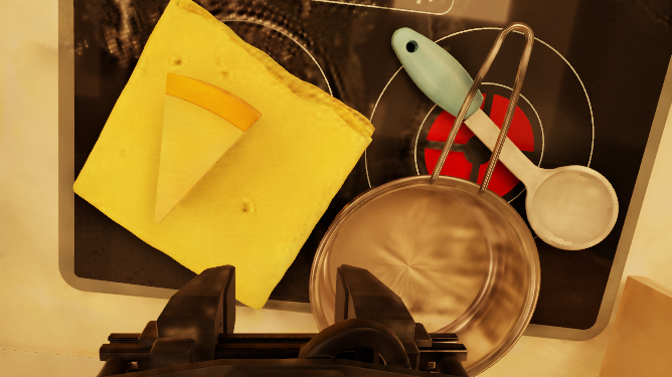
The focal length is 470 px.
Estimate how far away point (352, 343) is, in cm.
11.5
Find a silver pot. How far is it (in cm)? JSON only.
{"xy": [394, 233], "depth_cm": 22.7}
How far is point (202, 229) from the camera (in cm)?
21.8
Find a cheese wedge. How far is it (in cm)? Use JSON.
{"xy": [187, 144], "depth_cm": 17.4}
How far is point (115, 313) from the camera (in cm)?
24.2
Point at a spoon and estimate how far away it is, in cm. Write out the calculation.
Location: (571, 222)
Edge pixels: (538, 237), (566, 165)
Apparent span = √((566 - 538)² + (237 - 165)²) = 77 px
Physical span ≈ 3.4 cm
Distance = focal length × physical span / apparent span = 470 × 3.4 / 77 = 20.8 cm
